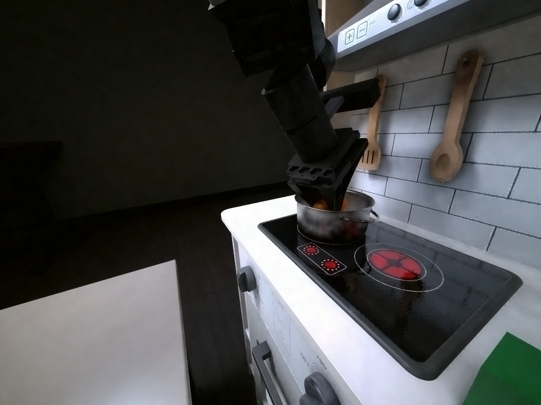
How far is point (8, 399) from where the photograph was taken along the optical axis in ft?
0.756

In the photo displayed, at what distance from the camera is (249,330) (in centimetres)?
43.8

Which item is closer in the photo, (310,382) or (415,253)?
(310,382)

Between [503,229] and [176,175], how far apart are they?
215.1 centimetres

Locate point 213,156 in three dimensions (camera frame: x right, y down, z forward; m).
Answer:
(-0.610, -0.491, 2.088)

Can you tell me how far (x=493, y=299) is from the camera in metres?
0.183

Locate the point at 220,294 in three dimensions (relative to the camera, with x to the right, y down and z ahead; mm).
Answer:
(-238, 439, 927)

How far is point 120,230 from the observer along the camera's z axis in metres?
1.637

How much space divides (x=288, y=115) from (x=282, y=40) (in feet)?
0.215

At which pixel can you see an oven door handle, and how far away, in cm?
(264, 348), 31.4 cm

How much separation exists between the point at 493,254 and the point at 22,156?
2.026m

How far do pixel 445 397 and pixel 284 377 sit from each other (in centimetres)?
22.2

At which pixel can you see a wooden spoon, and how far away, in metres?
(445,163), 0.262 metres

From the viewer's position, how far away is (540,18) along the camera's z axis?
19.0cm

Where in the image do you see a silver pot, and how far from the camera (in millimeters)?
(318, 219), 275 millimeters

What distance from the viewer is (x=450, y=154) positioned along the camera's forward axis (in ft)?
0.823

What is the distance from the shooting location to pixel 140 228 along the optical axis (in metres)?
1.648

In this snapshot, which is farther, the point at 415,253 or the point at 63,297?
the point at 63,297

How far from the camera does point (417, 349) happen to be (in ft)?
0.474

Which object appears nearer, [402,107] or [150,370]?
[150,370]
